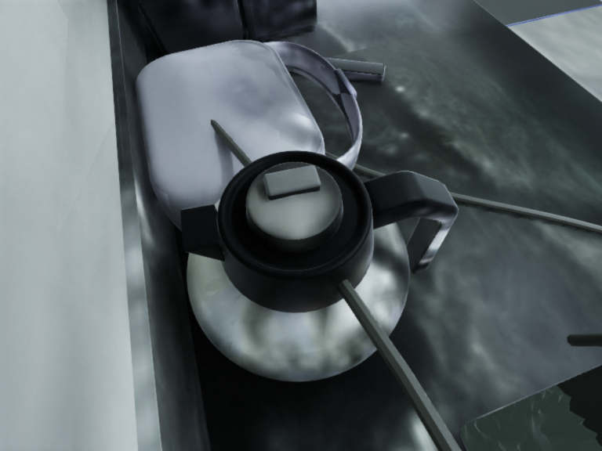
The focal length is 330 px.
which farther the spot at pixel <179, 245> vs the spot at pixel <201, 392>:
The spot at pixel <179, 245>.
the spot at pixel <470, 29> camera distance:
563 mm.
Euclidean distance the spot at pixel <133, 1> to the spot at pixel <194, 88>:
411 mm.
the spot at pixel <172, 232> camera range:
351 mm.
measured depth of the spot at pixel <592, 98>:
467 mm.
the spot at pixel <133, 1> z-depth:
586 mm.
